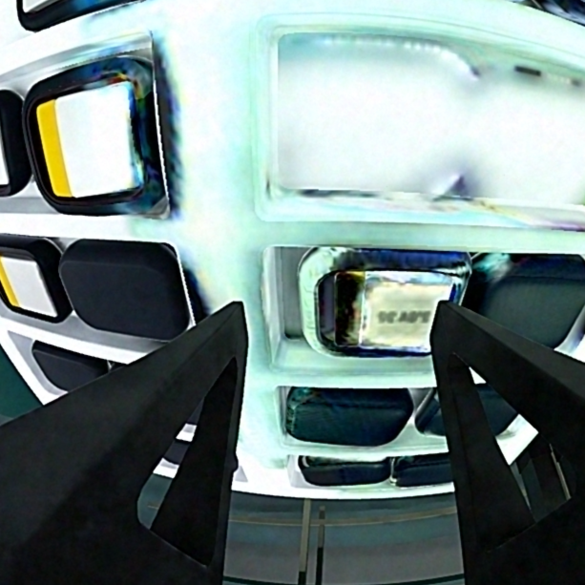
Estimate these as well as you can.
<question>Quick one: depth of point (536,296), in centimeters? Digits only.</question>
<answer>8.4</answer>
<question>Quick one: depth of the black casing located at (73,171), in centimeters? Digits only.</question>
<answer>7.6</answer>
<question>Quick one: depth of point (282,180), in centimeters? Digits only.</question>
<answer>8.8</answer>
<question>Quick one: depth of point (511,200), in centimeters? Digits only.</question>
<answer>8.1</answer>
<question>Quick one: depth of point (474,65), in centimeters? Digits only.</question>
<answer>6.2</answer>
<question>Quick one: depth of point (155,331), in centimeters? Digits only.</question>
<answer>11.0</answer>
